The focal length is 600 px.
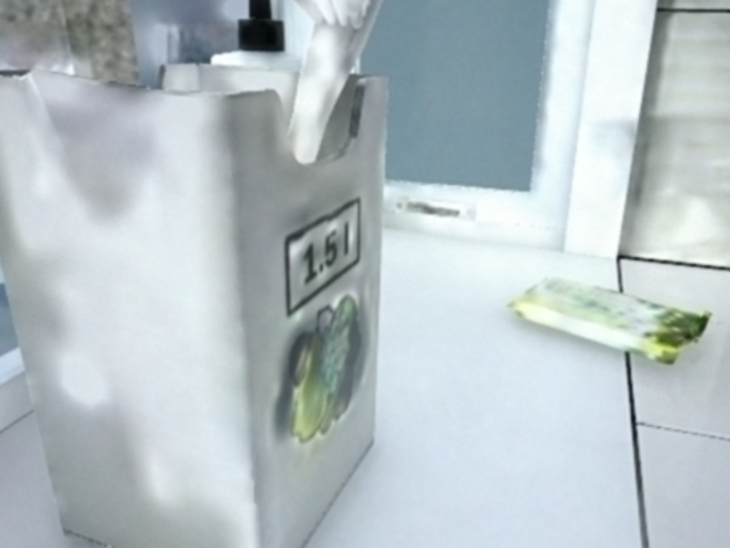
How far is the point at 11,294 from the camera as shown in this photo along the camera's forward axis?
0.679 ft

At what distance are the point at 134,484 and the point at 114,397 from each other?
0.118ft

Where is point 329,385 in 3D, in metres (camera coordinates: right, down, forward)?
(-0.013, 0.044, 0.237)

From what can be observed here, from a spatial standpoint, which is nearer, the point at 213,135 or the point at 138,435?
the point at 213,135

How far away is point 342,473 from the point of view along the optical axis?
267mm

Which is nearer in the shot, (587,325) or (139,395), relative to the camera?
(139,395)

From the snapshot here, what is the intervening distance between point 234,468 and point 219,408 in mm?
22

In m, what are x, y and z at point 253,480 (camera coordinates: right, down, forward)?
(-0.035, 0.065, 0.193)

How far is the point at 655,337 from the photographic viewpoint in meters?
0.380

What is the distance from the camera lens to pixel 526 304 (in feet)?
1.403

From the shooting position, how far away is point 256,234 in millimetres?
170

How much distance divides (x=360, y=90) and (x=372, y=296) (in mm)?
89

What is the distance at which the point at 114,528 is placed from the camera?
232mm

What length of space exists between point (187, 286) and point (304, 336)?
0.049 metres

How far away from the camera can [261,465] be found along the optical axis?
0.195 metres

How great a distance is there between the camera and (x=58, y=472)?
233 millimetres

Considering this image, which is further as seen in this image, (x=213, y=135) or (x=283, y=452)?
(x=283, y=452)
